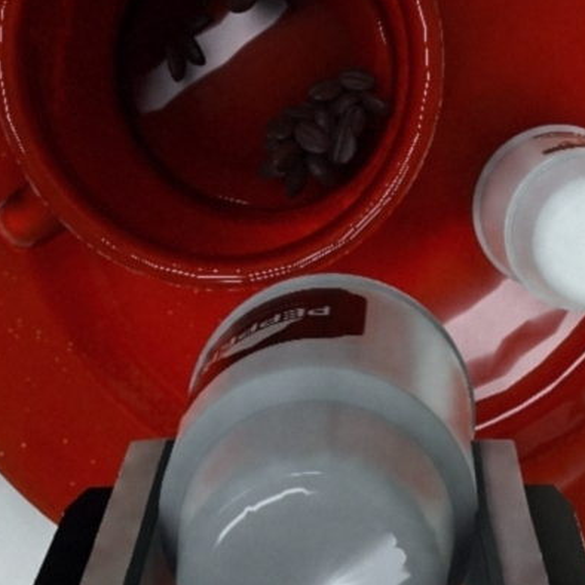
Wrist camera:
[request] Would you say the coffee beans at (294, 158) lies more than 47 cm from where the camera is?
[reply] Nope
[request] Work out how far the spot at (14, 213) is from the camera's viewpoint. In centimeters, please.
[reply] 25.2 cm
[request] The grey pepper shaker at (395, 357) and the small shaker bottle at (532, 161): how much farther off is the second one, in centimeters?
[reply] 12.1 cm
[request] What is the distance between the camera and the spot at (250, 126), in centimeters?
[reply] 30.1 cm
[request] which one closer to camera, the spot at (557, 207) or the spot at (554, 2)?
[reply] The spot at (557, 207)
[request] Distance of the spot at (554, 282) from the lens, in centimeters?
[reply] 23.7 cm
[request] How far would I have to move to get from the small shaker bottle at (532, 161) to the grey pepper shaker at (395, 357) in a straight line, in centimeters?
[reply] 13.5 cm
